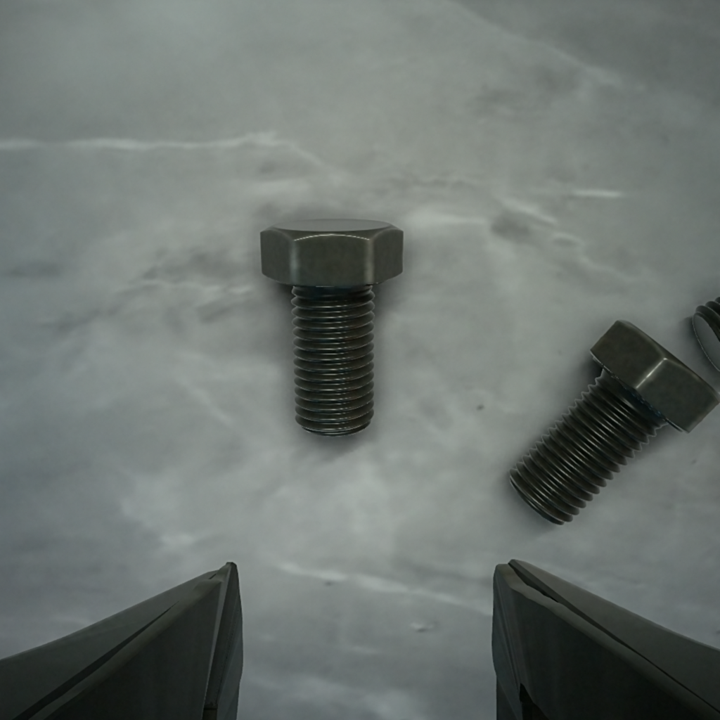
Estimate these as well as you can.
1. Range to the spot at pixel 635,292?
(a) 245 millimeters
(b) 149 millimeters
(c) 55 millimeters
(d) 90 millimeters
(b)
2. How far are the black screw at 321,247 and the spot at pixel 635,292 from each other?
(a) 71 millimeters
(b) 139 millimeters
(a)
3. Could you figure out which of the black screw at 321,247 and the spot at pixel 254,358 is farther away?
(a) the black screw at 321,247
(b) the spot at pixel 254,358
(b)
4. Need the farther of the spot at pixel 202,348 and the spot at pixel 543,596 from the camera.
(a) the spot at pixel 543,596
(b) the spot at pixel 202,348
(b)
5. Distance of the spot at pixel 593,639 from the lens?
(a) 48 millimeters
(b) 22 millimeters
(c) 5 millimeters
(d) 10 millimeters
(a)
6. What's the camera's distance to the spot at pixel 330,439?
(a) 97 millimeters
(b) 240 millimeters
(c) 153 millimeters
(c)
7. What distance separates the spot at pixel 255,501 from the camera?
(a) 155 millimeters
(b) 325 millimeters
(a)
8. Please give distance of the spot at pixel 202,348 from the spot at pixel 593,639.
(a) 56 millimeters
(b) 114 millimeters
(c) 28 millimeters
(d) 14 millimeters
(b)
